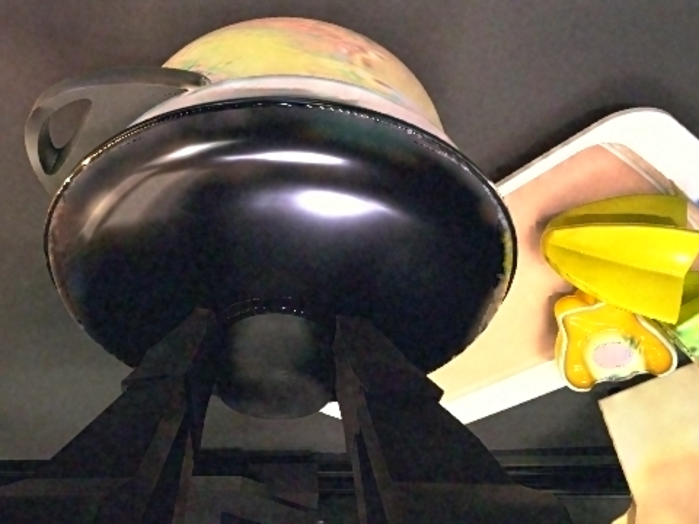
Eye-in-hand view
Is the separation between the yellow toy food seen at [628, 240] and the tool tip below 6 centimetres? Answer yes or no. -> no
